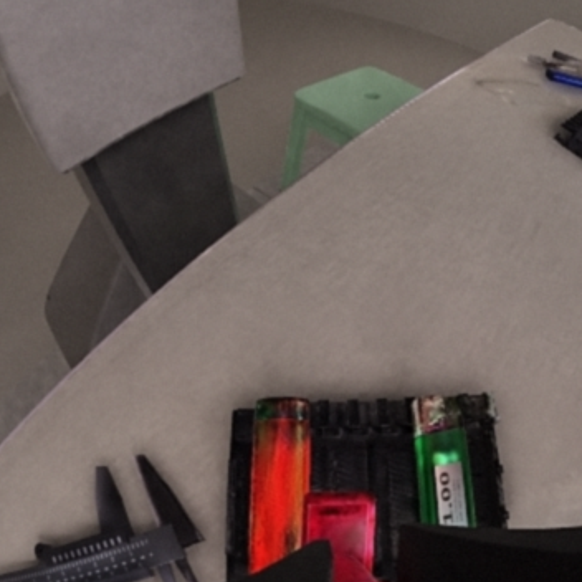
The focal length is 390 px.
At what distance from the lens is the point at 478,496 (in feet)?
0.459

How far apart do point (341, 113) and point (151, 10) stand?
0.658m

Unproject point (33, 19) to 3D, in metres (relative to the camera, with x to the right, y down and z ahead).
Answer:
(-0.143, -0.146, 0.145)

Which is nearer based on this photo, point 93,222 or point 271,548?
point 271,548

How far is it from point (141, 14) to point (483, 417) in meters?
0.289

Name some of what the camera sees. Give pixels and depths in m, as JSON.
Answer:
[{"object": "black vernier caliper", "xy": [70, 561], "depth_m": 0.129}, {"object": "green lighter", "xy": [434, 468], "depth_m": 0.126}]

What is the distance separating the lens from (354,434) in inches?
5.95

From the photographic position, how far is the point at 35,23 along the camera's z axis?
14.7 cm

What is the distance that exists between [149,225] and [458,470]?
300 millimetres

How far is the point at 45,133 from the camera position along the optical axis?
195 millimetres

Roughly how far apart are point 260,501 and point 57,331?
26.00 inches

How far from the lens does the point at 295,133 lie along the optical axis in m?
0.919

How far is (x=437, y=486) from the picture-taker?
0.400 ft

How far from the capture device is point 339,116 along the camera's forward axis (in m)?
0.774

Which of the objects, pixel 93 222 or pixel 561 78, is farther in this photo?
pixel 93 222

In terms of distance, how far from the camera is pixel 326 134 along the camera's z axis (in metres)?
0.840

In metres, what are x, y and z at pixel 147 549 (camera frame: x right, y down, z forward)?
(-0.063, 0.110, 0.135)

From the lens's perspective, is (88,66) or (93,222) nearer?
(88,66)
